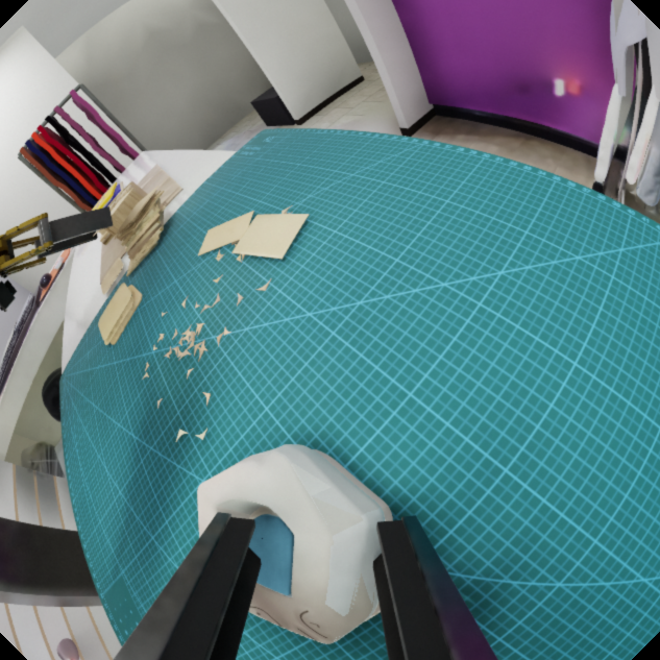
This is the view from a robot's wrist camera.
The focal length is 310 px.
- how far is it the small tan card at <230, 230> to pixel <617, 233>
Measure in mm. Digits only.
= 269
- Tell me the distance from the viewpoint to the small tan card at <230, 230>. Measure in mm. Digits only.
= 239
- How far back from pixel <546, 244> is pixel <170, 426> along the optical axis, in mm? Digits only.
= 52
